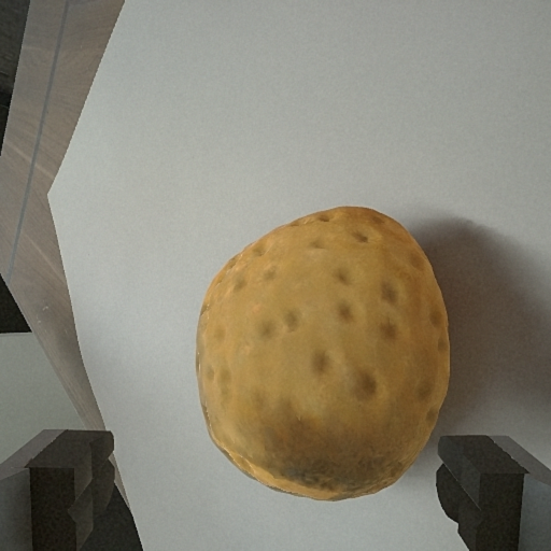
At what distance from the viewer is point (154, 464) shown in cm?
28.4

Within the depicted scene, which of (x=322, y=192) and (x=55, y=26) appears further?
(x=55, y=26)

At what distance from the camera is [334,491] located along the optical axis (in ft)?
0.332

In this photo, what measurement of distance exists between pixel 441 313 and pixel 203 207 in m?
0.200

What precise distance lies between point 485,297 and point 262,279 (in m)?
0.094

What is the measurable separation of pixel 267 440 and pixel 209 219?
0.193 meters

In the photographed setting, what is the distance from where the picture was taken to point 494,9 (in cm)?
15.4

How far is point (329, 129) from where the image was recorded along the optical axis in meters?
0.205

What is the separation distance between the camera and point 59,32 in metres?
0.553

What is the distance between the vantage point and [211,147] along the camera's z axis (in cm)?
27.3

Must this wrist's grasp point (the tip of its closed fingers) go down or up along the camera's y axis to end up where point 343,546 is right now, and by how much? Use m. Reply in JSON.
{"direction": "down", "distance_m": 0.089}

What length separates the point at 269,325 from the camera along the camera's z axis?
112 millimetres

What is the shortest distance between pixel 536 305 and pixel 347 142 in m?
0.117

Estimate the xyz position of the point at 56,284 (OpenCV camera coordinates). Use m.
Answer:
(-0.290, 0.012, 0.488)

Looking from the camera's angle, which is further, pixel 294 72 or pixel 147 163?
pixel 147 163

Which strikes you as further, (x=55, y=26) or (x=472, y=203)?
(x=55, y=26)

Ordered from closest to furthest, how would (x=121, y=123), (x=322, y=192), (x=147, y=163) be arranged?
(x=322, y=192), (x=147, y=163), (x=121, y=123)

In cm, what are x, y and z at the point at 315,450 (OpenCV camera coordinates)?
(1.1, 4.6, 9.6)

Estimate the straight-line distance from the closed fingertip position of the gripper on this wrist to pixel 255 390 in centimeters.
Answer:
2.1

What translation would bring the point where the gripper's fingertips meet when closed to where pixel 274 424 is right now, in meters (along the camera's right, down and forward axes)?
(0.000, -0.003, 0.011)

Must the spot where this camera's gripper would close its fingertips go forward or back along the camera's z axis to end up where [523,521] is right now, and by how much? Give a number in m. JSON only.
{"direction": "back", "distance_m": 0.019}

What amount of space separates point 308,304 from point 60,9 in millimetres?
695

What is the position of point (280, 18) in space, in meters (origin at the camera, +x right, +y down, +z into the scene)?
(0.003, -0.164, 0.236)

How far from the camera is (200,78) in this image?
288 mm

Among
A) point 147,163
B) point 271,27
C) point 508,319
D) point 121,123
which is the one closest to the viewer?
point 508,319

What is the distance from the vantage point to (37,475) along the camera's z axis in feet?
0.228

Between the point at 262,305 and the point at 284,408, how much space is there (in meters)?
0.031
